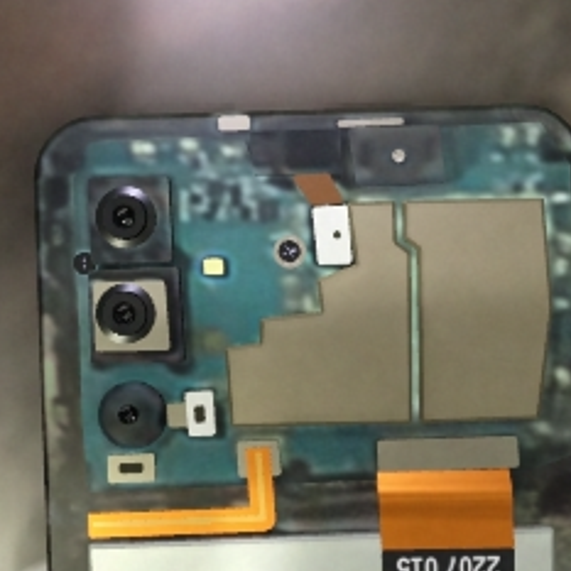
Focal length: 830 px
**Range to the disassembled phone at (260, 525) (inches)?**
4.3

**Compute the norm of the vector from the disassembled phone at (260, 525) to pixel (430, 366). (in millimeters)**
31

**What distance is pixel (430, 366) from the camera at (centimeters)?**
10.8

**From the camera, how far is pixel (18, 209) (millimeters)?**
118

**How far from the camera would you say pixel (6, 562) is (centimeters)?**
11.9

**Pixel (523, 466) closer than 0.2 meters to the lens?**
yep

